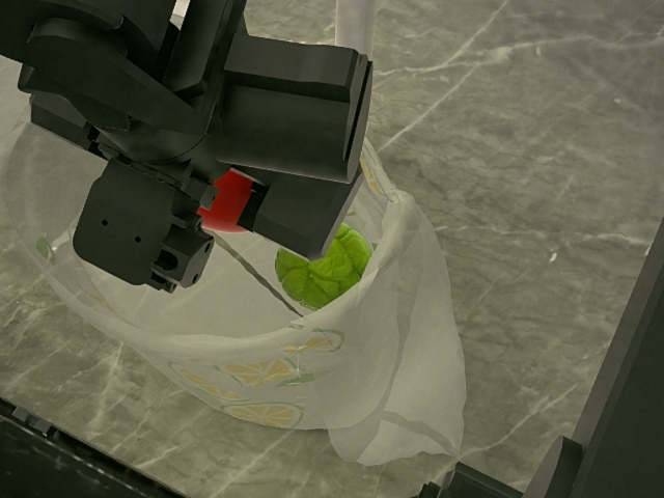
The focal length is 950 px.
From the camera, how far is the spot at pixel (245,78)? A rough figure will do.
roughly 0.39 m
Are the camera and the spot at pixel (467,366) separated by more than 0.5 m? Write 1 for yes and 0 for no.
1
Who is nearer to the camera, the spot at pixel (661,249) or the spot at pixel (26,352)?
the spot at pixel (661,249)
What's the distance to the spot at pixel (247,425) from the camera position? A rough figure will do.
roughly 0.67 m
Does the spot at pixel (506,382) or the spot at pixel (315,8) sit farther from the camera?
the spot at pixel (315,8)
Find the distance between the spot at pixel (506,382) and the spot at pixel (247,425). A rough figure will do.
roughly 0.19 m
